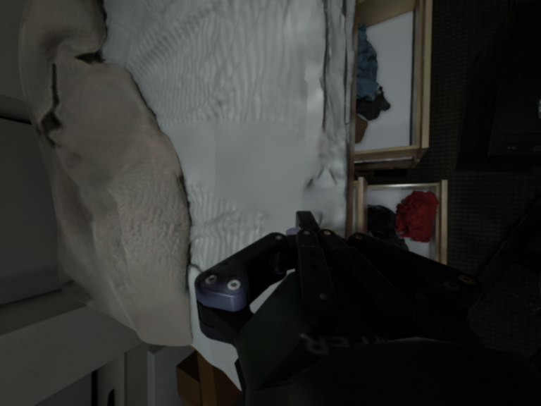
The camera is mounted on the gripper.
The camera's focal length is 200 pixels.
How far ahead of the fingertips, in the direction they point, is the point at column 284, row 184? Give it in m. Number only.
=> 0.254
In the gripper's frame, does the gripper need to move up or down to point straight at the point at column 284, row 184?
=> down
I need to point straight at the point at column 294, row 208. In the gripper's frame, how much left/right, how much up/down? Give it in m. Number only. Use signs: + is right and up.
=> [0.029, -0.085]
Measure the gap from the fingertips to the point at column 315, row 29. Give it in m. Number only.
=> 0.433
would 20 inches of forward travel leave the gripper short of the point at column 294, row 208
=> no
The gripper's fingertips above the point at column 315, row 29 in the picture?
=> no
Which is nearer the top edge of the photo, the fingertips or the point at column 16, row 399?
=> the fingertips
